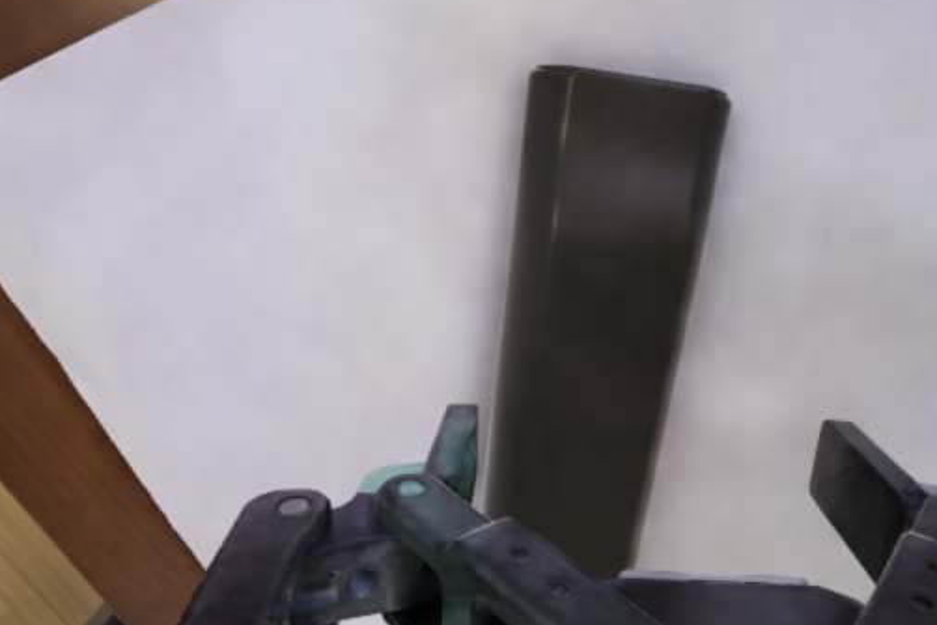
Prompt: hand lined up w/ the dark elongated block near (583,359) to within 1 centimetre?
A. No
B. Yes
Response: A

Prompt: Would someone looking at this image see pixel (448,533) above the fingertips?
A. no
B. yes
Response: A

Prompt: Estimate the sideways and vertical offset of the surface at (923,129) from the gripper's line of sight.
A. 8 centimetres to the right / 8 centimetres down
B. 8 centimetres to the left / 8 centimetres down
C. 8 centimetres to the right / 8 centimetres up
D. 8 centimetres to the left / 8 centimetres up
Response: C

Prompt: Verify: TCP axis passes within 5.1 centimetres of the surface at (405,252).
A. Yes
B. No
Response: B

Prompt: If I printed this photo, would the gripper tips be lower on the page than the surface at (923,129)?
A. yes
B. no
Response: A

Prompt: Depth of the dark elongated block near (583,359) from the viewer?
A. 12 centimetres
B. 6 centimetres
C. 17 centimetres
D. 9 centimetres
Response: C

